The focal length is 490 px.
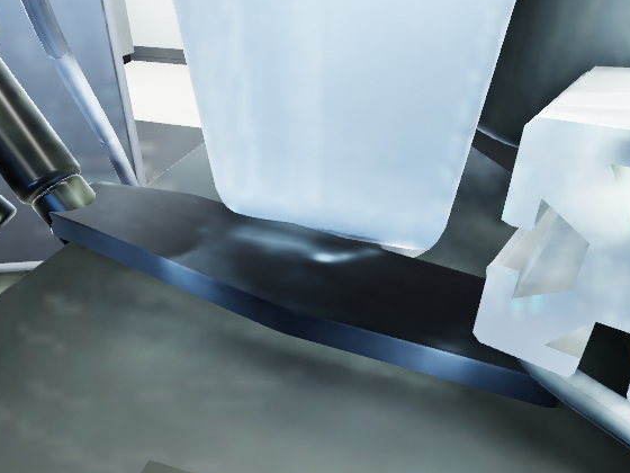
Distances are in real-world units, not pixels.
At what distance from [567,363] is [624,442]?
13 millimetres

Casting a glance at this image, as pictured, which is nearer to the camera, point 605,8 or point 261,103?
point 605,8

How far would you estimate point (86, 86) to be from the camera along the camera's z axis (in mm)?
134

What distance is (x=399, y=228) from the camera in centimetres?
12.1

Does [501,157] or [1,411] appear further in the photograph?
[501,157]

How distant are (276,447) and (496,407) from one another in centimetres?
4.0

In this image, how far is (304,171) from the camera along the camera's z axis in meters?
0.119

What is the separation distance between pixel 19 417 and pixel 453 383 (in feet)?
0.261

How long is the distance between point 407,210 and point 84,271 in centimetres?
8.2

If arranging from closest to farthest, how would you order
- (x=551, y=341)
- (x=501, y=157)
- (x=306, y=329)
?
(x=551, y=341) → (x=306, y=329) → (x=501, y=157)

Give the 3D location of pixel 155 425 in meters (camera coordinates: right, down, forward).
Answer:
(-0.028, 0.033, 0.085)

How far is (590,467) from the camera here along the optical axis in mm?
79

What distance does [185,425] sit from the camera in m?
0.085

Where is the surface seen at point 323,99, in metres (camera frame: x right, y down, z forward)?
(0.002, -0.029, 0.107)

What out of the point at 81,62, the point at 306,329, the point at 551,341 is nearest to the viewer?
the point at 551,341

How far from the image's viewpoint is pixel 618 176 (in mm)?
64

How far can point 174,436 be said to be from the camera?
0.272ft

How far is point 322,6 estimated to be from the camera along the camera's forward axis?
9.5 centimetres

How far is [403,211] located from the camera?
117 millimetres

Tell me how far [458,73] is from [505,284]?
1.63 inches

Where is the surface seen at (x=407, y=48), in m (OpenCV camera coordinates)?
(0.017, -0.035, 0.095)

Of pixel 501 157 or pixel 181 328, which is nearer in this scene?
pixel 181 328
